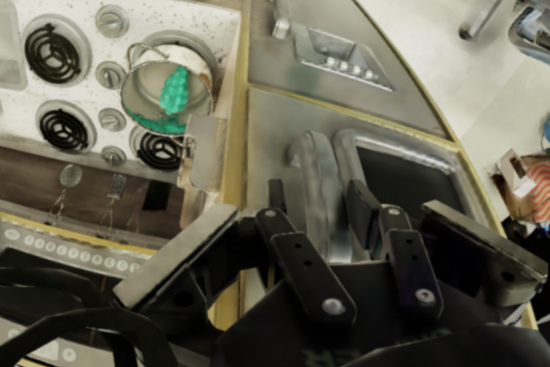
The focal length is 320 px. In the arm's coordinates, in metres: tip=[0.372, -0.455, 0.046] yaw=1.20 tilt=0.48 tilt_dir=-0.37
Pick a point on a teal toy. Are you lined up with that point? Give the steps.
Teal toy: at (173, 93)
Spot straight below the gripper: (304, 132)
Error right in the picture: about -0.145 m
Error up in the picture: about -0.110 m (as if seen from straight overhead; perspective puts the point's pixel above the landing spot)
Picture right, in the arm's axes = (cos(yaw), sin(yaw)) = (cos(1.20), sin(1.20)) = (0.362, 0.932)
Picture up, in the arm's axes = (-sin(yaw), cos(yaw)) = (-0.932, 0.362)
Move = error right * picture right + error up * picture up = -0.145 * (0.362, 0.932) + (-0.110) * (-0.932, 0.362) = (0.050, -0.175) m
Target = tip + move = (0.372, -0.455) + (0.050, -0.175) = (0.422, -0.630) m
Distance to move = sqrt(0.050^2 + (-0.175)^2) = 0.182 m
Lined up (within 0.02 m)? 0.182 >= 0.02, so no
